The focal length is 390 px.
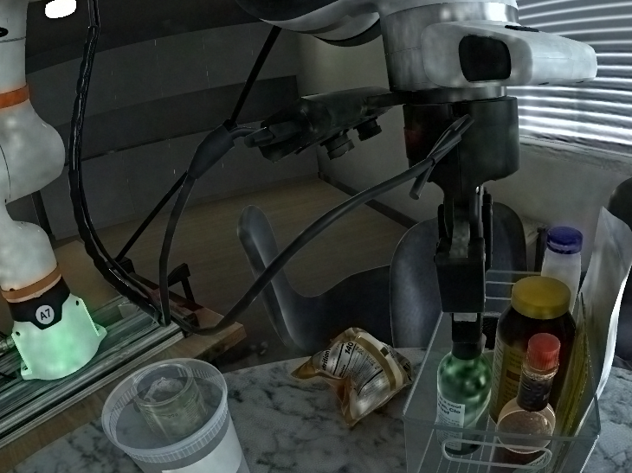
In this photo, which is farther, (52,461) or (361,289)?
(361,289)

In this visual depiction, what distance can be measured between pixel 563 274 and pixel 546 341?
14.3 centimetres

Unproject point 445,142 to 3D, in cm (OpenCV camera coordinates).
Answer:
(6.3, -4.6, 17.9)

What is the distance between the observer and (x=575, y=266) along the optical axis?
0.328m

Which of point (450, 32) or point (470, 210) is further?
point (470, 210)

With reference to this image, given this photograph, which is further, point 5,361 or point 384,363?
point 5,361

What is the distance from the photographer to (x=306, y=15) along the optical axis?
0.204 meters

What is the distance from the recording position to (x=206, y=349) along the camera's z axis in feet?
2.120

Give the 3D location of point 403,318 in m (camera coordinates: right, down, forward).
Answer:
(0.194, 0.185, 0.845)

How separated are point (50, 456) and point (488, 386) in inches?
21.09

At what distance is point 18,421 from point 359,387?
0.530 meters

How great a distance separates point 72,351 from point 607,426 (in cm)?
74.9

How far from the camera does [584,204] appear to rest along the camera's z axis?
4.339 feet

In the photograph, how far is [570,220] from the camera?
1417 mm

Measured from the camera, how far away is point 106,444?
40.7 cm

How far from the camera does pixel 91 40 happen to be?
276 millimetres

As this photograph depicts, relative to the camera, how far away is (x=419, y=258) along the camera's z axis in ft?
2.725
